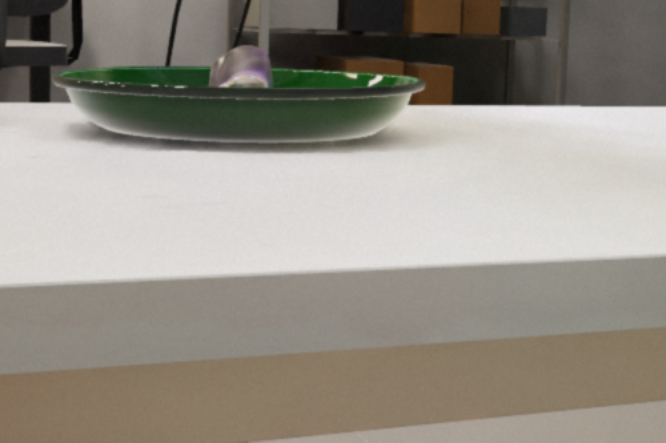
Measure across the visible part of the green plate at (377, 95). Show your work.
True span: about 19.0 cm
Edge pixels: (72, 101), (404, 108)
Apparent span = sqrt((404 - 72)^2 + (108 - 101)^2) = 332 px
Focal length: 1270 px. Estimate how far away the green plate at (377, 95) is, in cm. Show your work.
Depth = focal length * true span / apparent span = 1270 * 19.0 / 332 = 72.7 cm
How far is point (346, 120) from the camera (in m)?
0.715
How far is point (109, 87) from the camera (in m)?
0.686
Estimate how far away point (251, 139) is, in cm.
70.2
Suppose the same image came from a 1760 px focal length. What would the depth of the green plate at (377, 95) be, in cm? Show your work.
Depth = focal length * true span / apparent span = 1760 * 19.0 / 332 = 100.7 cm
